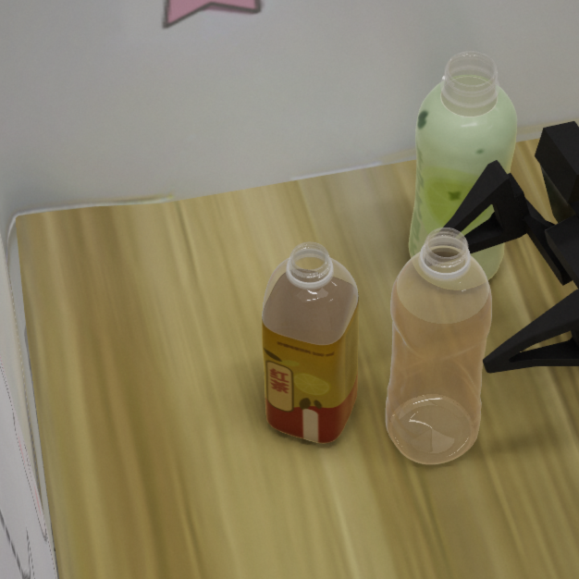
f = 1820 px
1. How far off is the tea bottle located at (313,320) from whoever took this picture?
roughly 1.2 meters
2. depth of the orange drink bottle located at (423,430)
roughly 1.2 meters
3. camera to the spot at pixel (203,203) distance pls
roughly 1.4 meters
